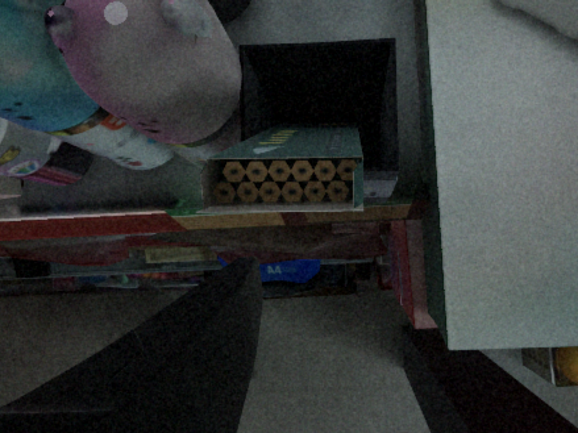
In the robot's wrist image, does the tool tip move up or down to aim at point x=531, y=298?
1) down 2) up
1
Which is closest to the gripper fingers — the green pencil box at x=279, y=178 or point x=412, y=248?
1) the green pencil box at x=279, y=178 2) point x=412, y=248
1
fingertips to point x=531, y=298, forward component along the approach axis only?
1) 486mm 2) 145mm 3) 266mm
2
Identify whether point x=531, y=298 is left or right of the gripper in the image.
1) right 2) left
1
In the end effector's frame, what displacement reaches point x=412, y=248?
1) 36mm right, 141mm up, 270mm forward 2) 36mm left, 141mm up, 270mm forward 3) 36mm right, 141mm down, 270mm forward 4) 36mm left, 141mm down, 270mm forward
3
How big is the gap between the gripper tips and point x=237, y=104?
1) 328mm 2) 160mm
2
